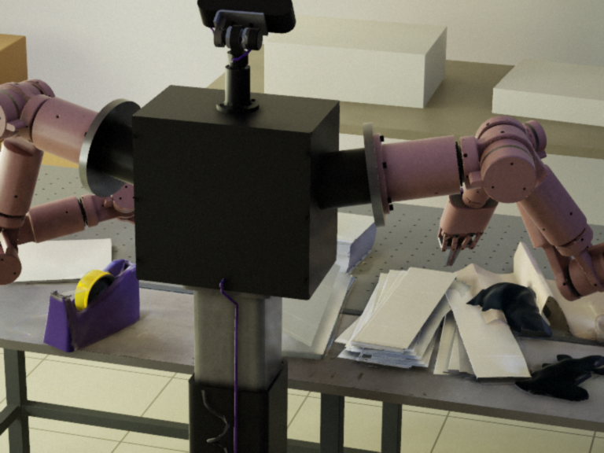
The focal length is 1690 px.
[INFO] which nearer the grey sheet seen at (402, 311) vs the surface at (205, 18): The surface at (205, 18).
[INFO] the purple tape dispenser seen at (67, 327) distance from viewpoint: 3.08 m.
[INFO] range to the thin rectangular sheet seen at (485, 339): 3.12 m.
